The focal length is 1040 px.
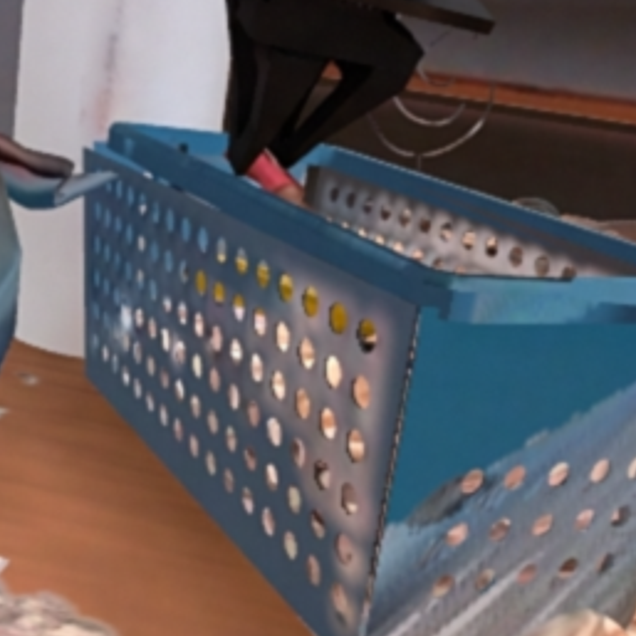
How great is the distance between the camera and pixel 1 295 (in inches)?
12.69

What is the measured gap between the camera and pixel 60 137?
0.509m

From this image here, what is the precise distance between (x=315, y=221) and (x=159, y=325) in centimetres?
12.3

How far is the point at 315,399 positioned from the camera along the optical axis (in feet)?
0.988

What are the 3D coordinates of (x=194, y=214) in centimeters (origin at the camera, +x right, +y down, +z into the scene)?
(-4.4, -3.7, 36.7)

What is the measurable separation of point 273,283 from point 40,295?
24.7cm

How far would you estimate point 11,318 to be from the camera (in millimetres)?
337

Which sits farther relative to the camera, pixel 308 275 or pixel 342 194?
pixel 342 194

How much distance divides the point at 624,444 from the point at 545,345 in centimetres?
5.3

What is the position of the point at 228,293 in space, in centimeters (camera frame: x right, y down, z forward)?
(-3.0, -0.8, 34.6)

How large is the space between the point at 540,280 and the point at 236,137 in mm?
198

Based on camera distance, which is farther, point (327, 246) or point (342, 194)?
point (342, 194)

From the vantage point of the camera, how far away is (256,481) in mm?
340

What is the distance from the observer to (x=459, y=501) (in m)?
0.286

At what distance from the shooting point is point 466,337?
0.868 feet

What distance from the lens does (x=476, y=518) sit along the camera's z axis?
0.292 meters
